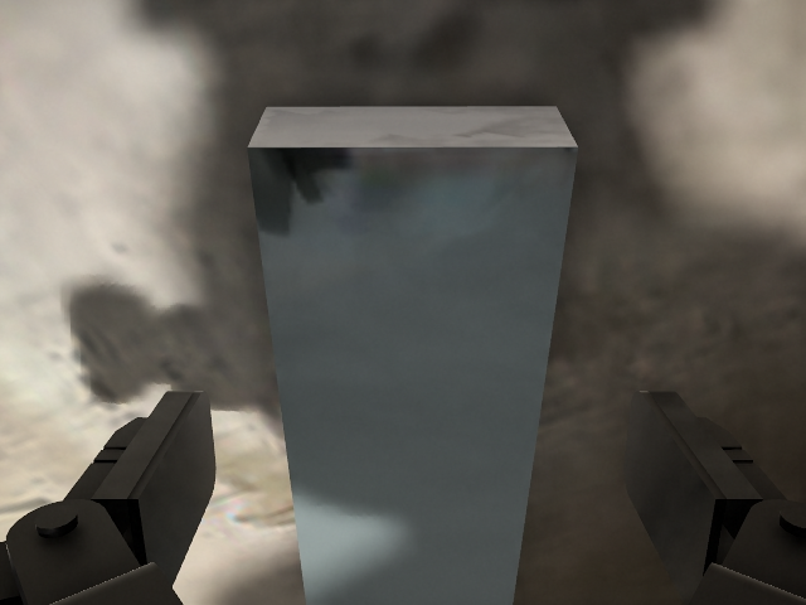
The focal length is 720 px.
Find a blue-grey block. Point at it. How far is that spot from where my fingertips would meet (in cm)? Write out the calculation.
Where the fingertips would meet: at (419, 424), depth ≈ 14.2 cm
Blue-grey block: at (428, 201), depth ≈ 11.4 cm
Ahead = object depth - fingertip depth = 11.4 - 14.2 = -2.8 cm
Right of the fingertips ≈ 0.1 cm
Down from the fingertips ≈ -4.0 cm
Total distance = √(ahead² + right² + down²) = √((-2.8)² + 0.1² + (-4.0)²) = 4.9 cm
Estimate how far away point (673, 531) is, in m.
0.116
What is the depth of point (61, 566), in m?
0.085
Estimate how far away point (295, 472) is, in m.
0.149
